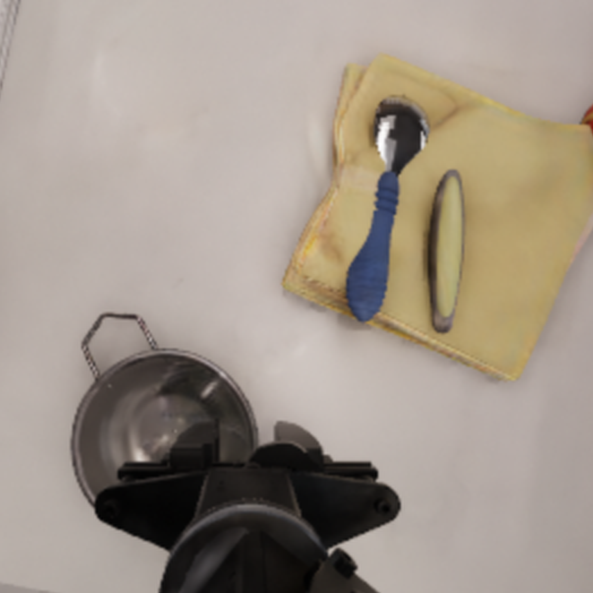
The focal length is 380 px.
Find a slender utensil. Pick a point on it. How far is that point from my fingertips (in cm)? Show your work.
Where the fingertips would meet: at (247, 446), depth: about 19.1 cm
Slender utensil: at (444, 293), depth: about 20.9 cm
Ahead = object depth - fingertip depth = 20.9 - 19.1 = 1.8 cm
Right of the fingertips: about 11.0 cm
Down from the fingertips: about -7.9 cm
Straight-line distance = sqrt(ahead^2 + right^2 + down^2) = sqrt(1.8^2 + 11.0^2 + (-7.9)^2) = 13.7 cm
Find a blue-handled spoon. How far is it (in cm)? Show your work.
Location: (363, 290)
Opposite edges: (367, 320), (406, 97)
Size in the image = sqrt((406 - 367)^2 + (320 - 97)^2) = 226 px
True size: about 12.9 cm
Depth = focal length * true size / size in the image = 380 * 12.9 / 226 = 21.7 cm
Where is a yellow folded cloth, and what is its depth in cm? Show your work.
Location: (537, 204)
Opposite edges: (402, 337), (487, 97)
Size in the image = sqrt((487 - 402)^2 + (337 - 97)^2) = 255 px
True size: about 14.6 cm
Depth = focal length * true size / size in the image = 380 * 14.6 / 255 = 21.8 cm
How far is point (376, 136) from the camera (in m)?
0.210
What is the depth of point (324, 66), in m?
0.235
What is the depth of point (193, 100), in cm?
23.5
